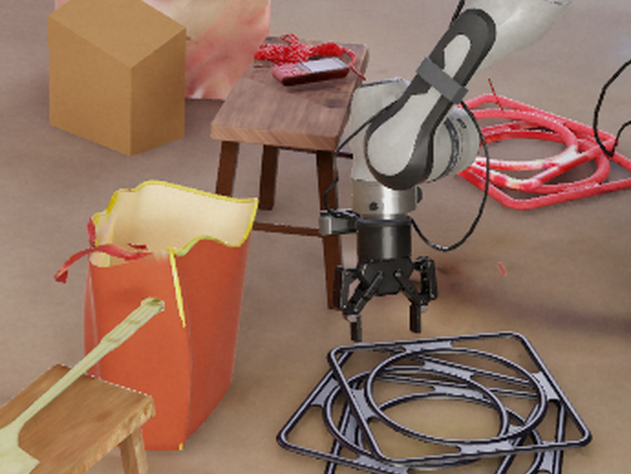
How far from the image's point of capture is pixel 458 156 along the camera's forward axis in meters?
2.452

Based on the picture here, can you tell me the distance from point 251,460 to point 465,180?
1.023m

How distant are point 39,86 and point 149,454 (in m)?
1.362

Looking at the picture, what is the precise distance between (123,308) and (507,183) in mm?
1103

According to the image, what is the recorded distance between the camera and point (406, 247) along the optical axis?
8.364 feet

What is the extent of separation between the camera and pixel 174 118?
3.564 m

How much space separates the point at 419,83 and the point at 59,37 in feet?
4.337

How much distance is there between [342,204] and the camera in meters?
3.365

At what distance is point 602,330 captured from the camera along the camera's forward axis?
2.993m

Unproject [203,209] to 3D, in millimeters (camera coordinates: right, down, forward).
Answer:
(-163, -40, 2757)

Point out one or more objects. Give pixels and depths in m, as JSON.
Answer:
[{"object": "wooden stool", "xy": [83, 423], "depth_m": 2.169}]

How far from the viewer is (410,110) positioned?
7.800 feet

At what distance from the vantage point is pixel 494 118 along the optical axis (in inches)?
148.14

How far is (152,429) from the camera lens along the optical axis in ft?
8.578

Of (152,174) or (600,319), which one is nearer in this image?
(600,319)

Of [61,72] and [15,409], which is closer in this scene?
[15,409]

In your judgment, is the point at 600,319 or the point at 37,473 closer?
the point at 37,473

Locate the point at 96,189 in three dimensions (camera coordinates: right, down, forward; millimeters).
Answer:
(-393, -85, 3374)
